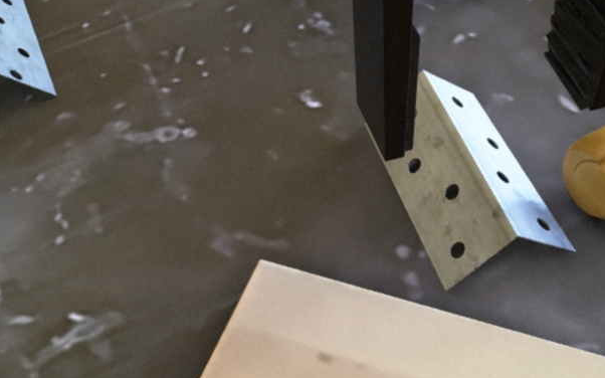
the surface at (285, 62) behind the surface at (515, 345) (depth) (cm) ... 11.6
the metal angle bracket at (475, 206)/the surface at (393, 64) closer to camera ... surface at (393, 64)
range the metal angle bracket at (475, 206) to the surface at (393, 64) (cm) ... 6.7
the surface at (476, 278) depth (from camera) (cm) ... 28.5
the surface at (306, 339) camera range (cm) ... 25.3
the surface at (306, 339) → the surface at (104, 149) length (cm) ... 12.7
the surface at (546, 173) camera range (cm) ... 31.6
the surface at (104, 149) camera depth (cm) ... 33.5
